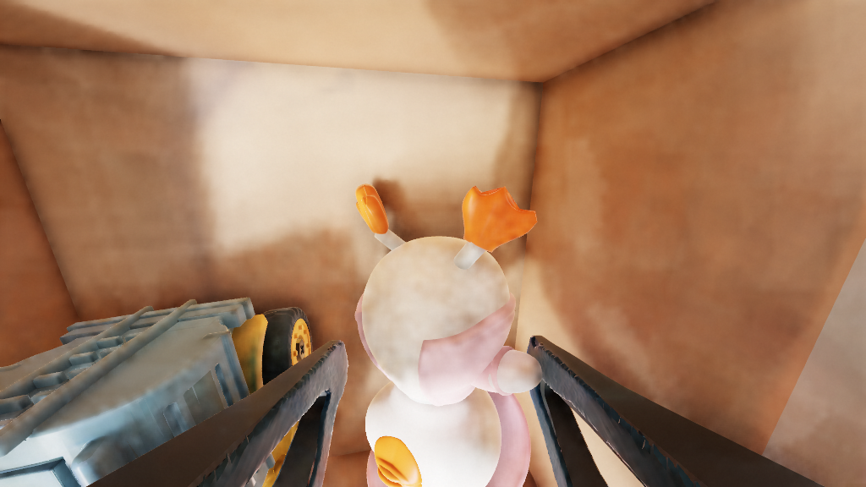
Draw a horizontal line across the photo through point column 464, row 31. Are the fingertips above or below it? below
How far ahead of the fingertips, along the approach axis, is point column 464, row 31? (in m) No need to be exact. ~0.01 m
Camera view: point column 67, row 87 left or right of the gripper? left
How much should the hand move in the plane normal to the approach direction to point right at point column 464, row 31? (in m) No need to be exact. right by 0.01 m, then up by 0.09 m
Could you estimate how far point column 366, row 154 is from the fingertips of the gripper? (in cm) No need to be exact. ~8 cm
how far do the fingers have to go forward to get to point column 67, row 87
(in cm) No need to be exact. ~2 cm
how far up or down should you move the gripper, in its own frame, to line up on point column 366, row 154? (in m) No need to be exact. up by 0.06 m
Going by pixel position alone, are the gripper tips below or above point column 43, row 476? above
